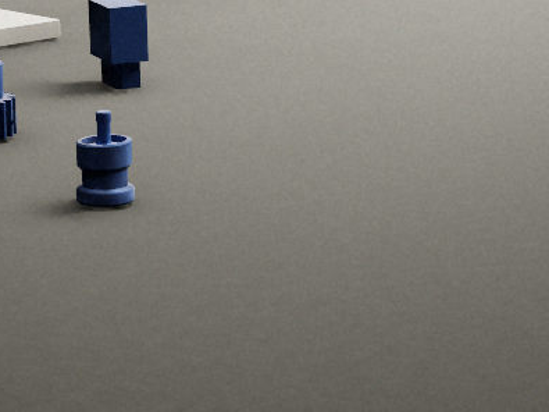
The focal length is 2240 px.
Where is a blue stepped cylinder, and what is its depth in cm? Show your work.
Position in the image: (104, 167)
Edges: (105, 110), (105, 207)
Size in the image = 207 − 110 = 97 px
Real size ≈ 2.3 cm
Depth = focal length × real size / size in the image = 2240 × 2.3 / 97 = 53.1 cm
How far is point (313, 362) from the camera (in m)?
0.412
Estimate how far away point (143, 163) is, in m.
0.580
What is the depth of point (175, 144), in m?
0.602
